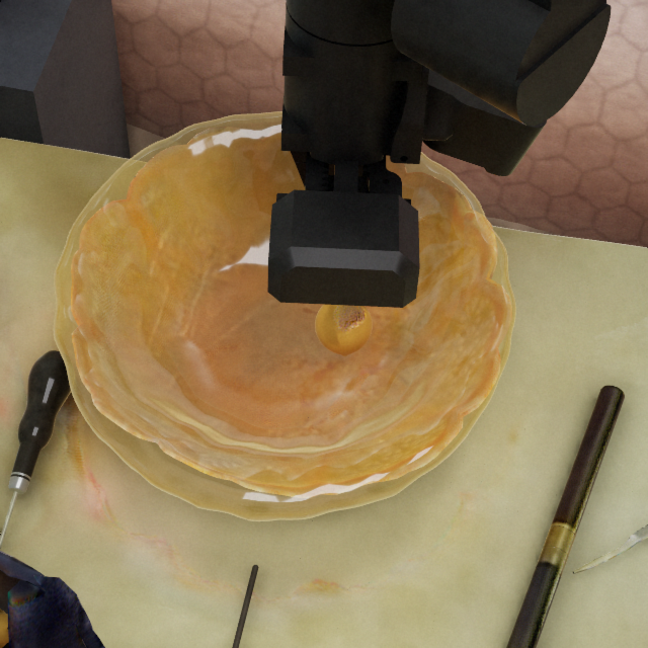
What's the depth to the thin dark rod at (239, 635)?
Answer: Approximately 66.9 cm.
What depth does the camera see the gourd at (342, 326) at?
Answer: Approximately 70.7 cm.
Find the distance between the black handled awl at (53, 382) and the camera.
Answer: Approximately 71.8 cm.
Please tell me the depth of the spot at pixel (13, 471) as seen from the camera.
Answer: Approximately 70.2 cm.
